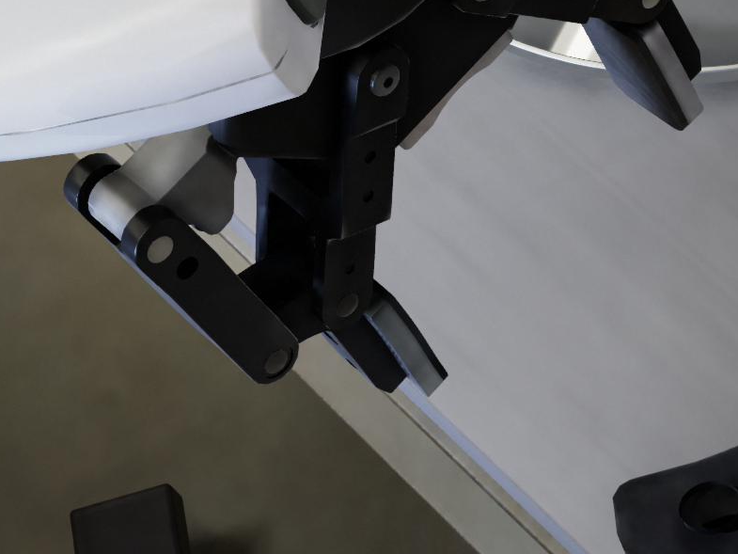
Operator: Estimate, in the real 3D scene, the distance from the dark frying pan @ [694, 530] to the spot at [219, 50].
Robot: 0.256 metres
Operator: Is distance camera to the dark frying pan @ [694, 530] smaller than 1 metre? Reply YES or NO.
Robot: YES
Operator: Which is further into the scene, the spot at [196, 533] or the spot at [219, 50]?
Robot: the spot at [196, 533]
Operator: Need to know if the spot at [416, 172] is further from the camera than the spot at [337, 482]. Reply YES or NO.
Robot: NO
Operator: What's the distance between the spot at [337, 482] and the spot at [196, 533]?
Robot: 0.099 metres
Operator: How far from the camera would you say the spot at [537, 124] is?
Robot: 0.765 metres
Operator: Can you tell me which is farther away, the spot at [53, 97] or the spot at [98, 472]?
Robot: the spot at [98, 472]
